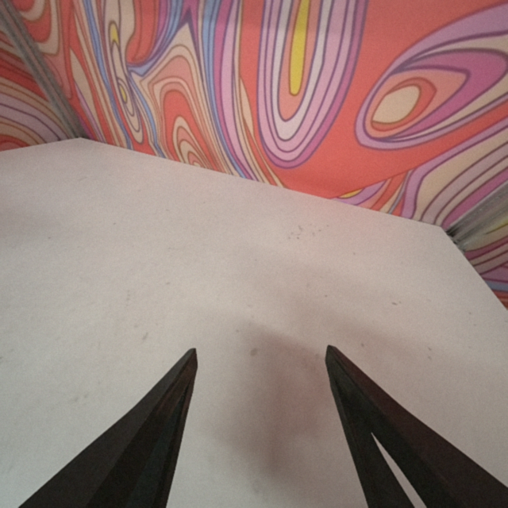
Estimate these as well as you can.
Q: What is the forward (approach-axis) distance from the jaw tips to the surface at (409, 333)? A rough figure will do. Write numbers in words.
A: three inches
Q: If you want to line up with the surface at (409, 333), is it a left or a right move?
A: right
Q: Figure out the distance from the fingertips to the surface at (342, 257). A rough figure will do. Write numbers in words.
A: nine inches
